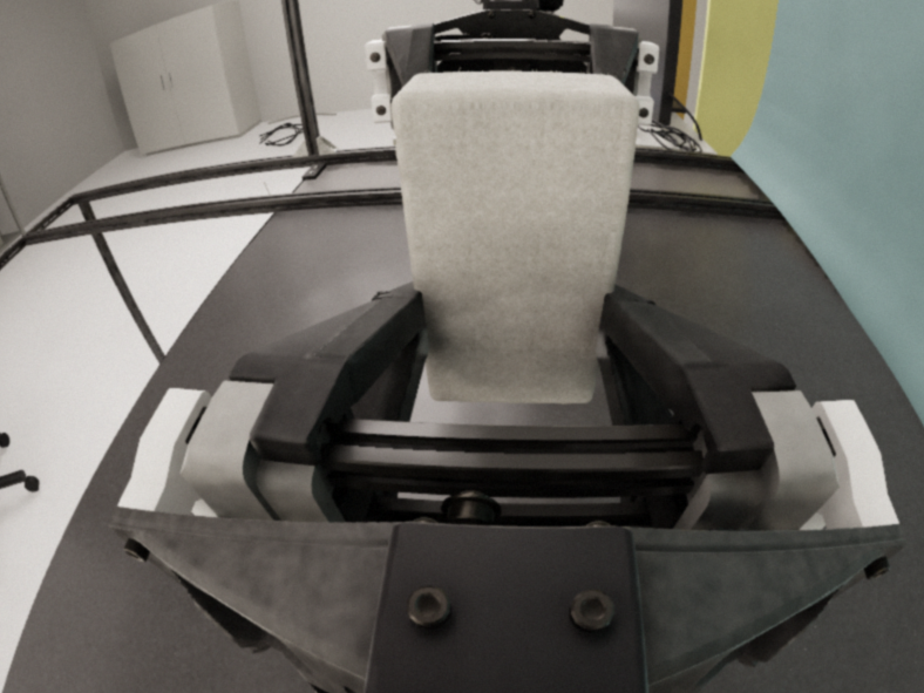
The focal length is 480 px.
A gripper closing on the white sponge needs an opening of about 2.2 in.
